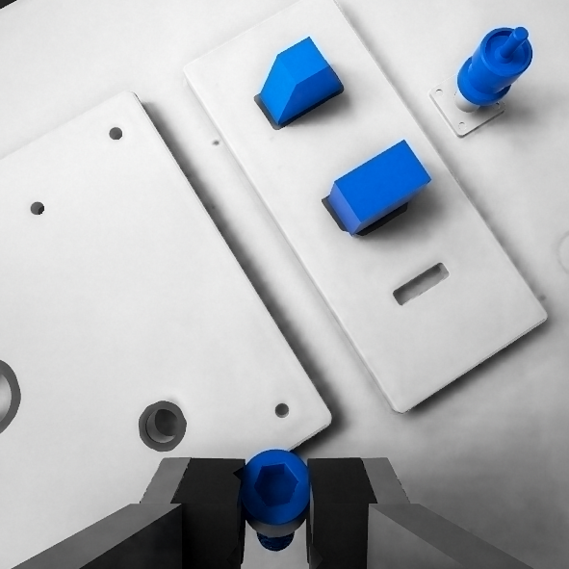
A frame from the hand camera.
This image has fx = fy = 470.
is the camera less than 20 centimetres away from the small blue fastener seen at x=283, y=490

Yep

Find out if the point at x=405, y=331 is farther than 5.6 centimetres from the camera

Yep

How far does the camera sit from the small blue block seen at x=281, y=93? A rough figure will do. Say it as you would aloud.

Twelve centimetres

Straight-line distance, the small blue block seen at x=281, y=93 to the small blue fastener seen at x=283, y=490? A rough figure will do. Say it as you would aloud.

Ten centimetres

